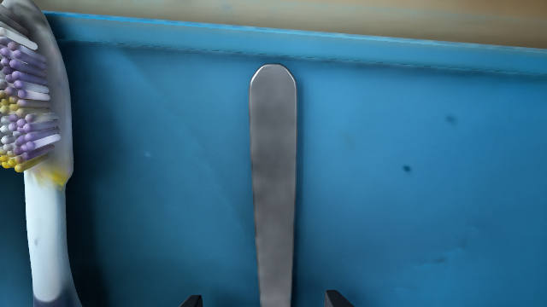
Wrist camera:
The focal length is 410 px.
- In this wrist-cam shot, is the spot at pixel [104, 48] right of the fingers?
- no
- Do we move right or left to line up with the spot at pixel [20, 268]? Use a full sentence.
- Aligning the TCP with the spot at pixel [20, 268] requires a shift to the left.
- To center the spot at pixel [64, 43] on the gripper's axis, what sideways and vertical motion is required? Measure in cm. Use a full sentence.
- The alignment correction needed for the spot at pixel [64, 43] in the gripper's own frame is 4.2 centimetres to the left and 6.8 centimetres up.
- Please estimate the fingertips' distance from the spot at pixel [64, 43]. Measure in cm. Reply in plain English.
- Straight-line range from the fingertips to the spot at pixel [64, 43]: 8.0 centimetres.
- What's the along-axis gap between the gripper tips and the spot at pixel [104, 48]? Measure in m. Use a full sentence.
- In the gripper's forward direction, the gap from the tips to the spot at pixel [104, 48] measures 0.005 metres.
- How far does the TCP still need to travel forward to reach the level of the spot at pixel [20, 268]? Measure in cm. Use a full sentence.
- The along-axis distance from the fingertips to the spot at pixel [20, 268] works out to 0.6 centimetres.
